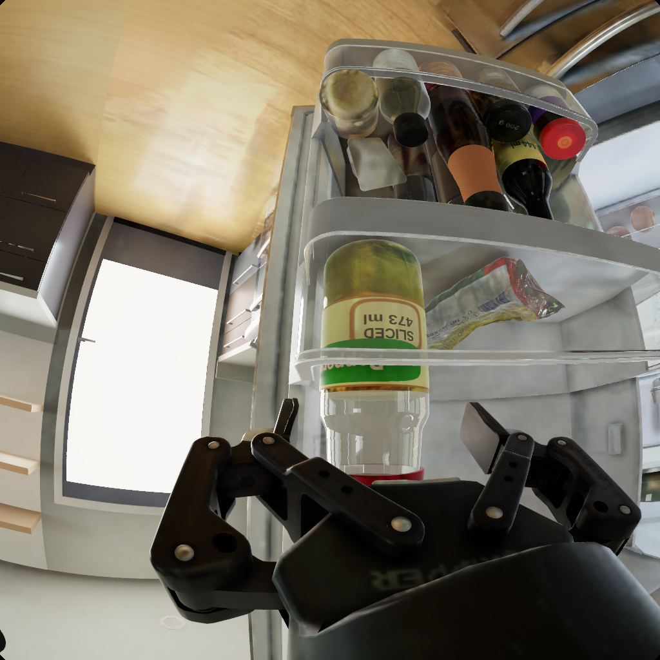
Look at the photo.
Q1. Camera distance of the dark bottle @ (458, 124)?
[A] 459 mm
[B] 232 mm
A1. B

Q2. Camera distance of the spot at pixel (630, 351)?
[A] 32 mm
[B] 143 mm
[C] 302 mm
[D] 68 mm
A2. B

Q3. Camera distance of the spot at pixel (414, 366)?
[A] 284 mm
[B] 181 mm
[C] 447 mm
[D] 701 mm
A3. B

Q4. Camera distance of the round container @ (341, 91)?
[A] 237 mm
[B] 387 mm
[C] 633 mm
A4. A

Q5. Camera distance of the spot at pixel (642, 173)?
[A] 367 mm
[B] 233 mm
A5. A

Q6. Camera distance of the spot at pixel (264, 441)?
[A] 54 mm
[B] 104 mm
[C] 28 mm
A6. B

